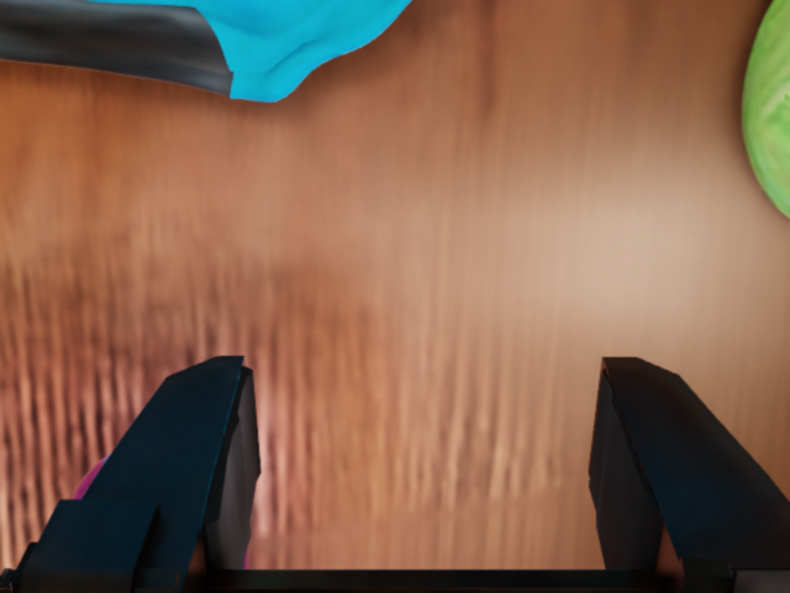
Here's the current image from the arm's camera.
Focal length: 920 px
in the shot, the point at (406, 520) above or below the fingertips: below
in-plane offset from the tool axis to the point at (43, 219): 7 cm to the left / 1 cm up
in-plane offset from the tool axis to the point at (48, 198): 7 cm to the left / 1 cm up
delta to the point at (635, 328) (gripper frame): 5 cm to the right / 2 cm down / 7 cm forward
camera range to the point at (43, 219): 19 cm
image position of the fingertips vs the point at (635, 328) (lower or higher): lower
